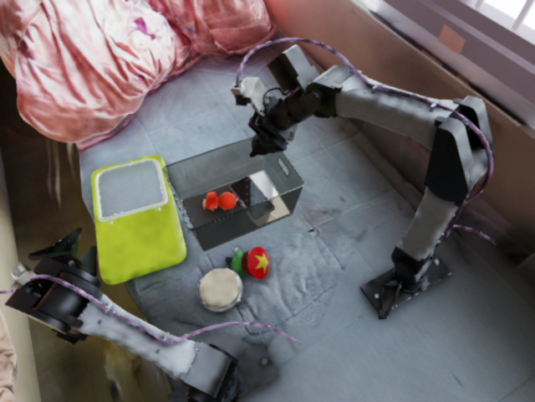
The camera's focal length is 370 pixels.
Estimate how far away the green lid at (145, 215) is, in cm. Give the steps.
Actual span ≈ 20.6 cm
Opposite edges: (95, 229), (176, 208)
Span in the image = √((176 - 95)² + (229 - 208)²) = 84 px
Depth = focal length × actual span / span in the image = 370 × 20.6 / 84 = 90.7 cm
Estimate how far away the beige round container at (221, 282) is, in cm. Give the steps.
Actual span ≈ 10.1 cm
Opposite edges: (197, 289), (242, 289)
Span in the image = 242 - 197 = 45 px
Depth = focal length × actual span / span in the image = 370 × 10.1 / 45 = 83.0 cm
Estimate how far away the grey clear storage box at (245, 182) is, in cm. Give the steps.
Actual span ≈ 31.3 cm
Opposite edges: (179, 210), (291, 164)
Span in the image = √((291 - 179)² + (210 - 164)²) = 121 px
Depth = focal length × actual span / span in the image = 370 × 31.3 / 121 = 95.7 cm
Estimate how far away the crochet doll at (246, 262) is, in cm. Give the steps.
Actual span ≈ 10.6 cm
Opposite edges: (225, 262), (268, 262)
Span in the image = 268 - 225 = 43 px
Depth = focal length × actual span / span in the image = 370 × 10.6 / 43 = 91.2 cm
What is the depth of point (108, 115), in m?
1.064
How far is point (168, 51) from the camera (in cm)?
113.5
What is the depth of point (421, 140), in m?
0.543
